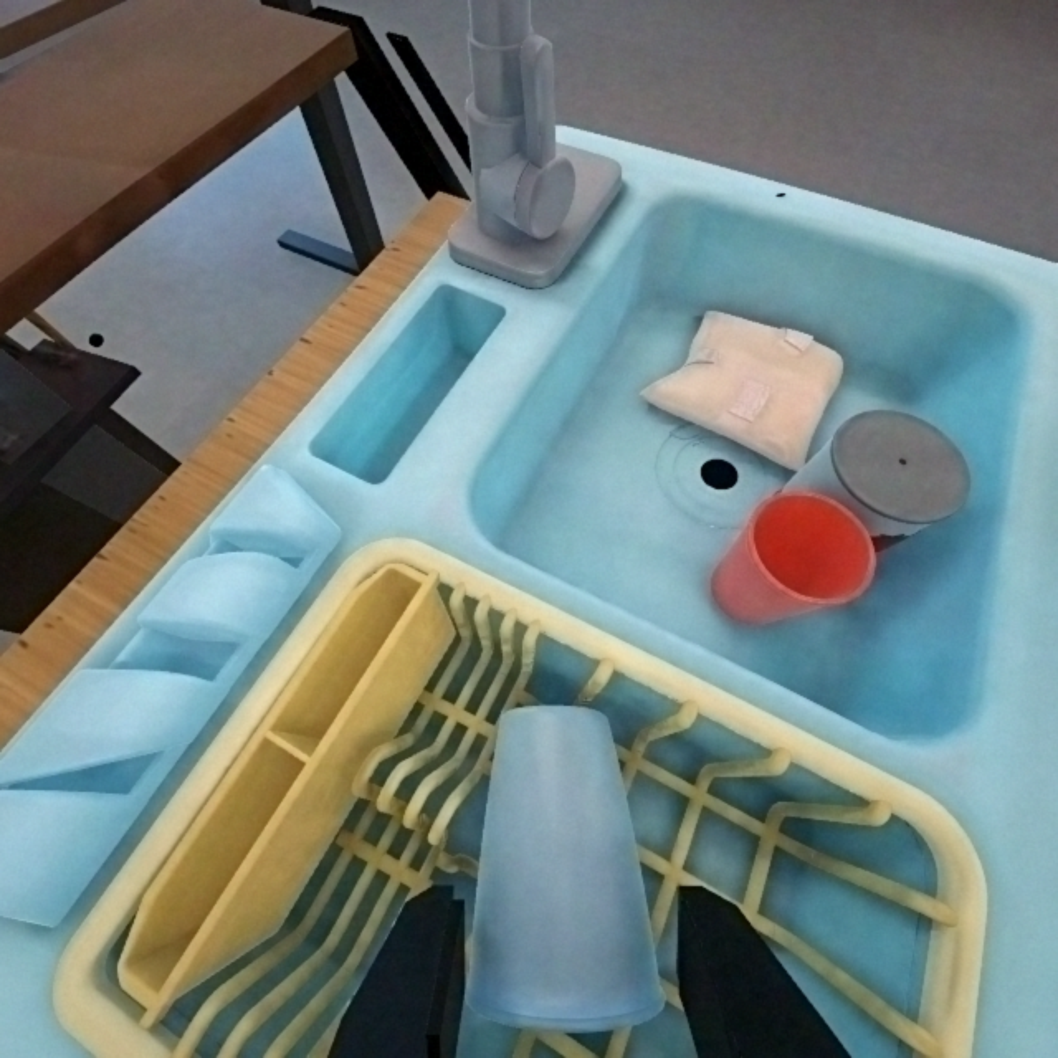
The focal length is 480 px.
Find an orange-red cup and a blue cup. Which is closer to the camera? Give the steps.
Orange-red cup: pixel (825, 562), depth ≈ 17.8 cm
Blue cup: pixel (548, 777), depth ≈ 13.3 cm
Comparison: 13.3 < 17.8
Answer: blue cup
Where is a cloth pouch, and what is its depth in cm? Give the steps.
Position in the image: (719, 389)
Endpoints: (689, 350), (823, 412)
Size in pixels = √((823 - 689)² + (412 - 350)²) = 148 px
Real size ≈ 7.1 cm
Depth = focal length × real size / size in pixels = 480 × 7.1 / 148 = 23.0 cm
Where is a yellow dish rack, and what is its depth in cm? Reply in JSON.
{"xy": [268, 848], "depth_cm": 11.8}
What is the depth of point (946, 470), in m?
0.164
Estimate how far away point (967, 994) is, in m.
0.104
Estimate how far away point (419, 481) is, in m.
0.164
